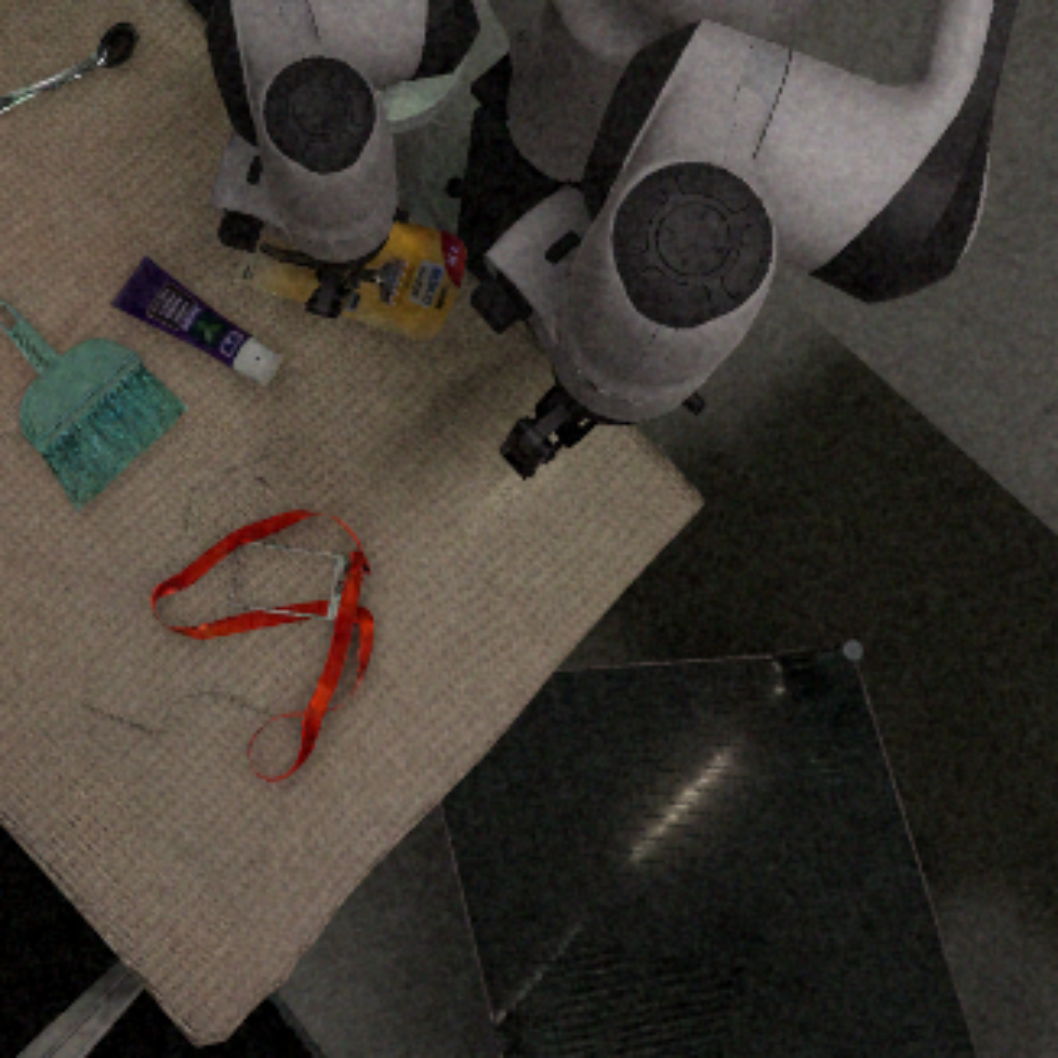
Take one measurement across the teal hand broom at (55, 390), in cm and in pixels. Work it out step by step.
Real size ≈ 10.3 cm
Edges: (19, 423), (110, 341)
Size in pixels = √((110 − 19)² + (423 − 341)²) = 122 px
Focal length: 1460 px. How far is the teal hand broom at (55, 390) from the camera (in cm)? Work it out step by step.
Distance from the camera = focal length × real size / size in pixels = 1460 × 10.3 / 122 = 123.3 cm
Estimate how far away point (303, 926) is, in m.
1.158
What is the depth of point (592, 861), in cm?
145.3
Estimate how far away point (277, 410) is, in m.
1.258
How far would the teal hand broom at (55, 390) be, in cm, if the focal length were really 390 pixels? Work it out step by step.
Distance from the camera = focal length × real size / size in pixels = 390 × 10.3 / 122 = 32.9 cm
